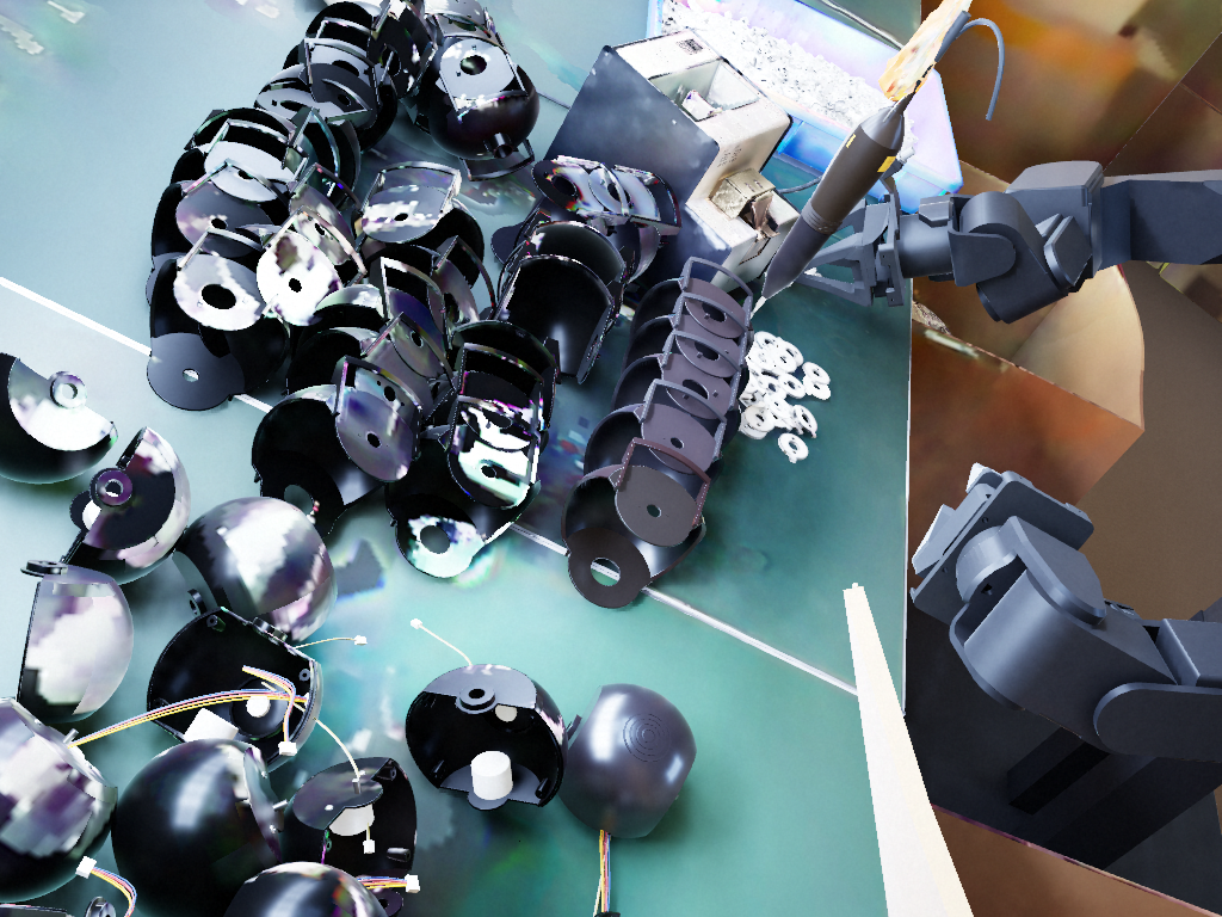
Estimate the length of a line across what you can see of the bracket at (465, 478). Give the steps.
Actual size ≈ 11.2 cm
Opposite edges: (398, 546), (524, 420)
Apparent size = sqrt((524 - 398)^2 + (546 - 420)^2) = 178 px
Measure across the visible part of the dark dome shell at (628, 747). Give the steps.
Actual size ≈ 8.8 cm
Opposite edges: (591, 828), (654, 691)
Apparent size = sqrt((654 - 591)^2 + (828 - 691)^2) = 151 px
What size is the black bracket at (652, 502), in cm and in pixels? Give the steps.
Actual size ≈ 11.3 cm
Opposite edges: (568, 571), (698, 466)
Apparent size = sqrt((698 - 568)^2 + (571 - 466)^2) = 167 px
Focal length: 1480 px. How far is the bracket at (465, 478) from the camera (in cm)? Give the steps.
Distance from the camera = focal length * actual size / apparent size = 1480 * 11.2 / 178 = 93.1 cm
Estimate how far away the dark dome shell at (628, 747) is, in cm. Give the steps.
Distance from the camera = focal length * actual size / apparent size = 1480 * 8.8 / 151 = 86.3 cm
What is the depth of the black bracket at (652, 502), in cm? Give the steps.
Distance from the camera = focal length * actual size / apparent size = 1480 * 11.3 / 167 = 100.1 cm
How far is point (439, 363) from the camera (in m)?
0.951
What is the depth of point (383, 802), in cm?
78.0
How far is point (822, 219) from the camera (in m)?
1.159
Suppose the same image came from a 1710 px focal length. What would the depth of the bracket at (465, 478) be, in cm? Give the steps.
Distance from the camera = focal length * actual size / apparent size = 1710 * 11.2 / 178 = 107.6 cm
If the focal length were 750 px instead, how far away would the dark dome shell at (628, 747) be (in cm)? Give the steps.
Distance from the camera = focal length * actual size / apparent size = 750 * 8.8 / 151 = 43.7 cm
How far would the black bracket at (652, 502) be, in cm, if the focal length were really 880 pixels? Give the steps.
Distance from the camera = focal length * actual size / apparent size = 880 * 11.3 / 167 = 59.5 cm
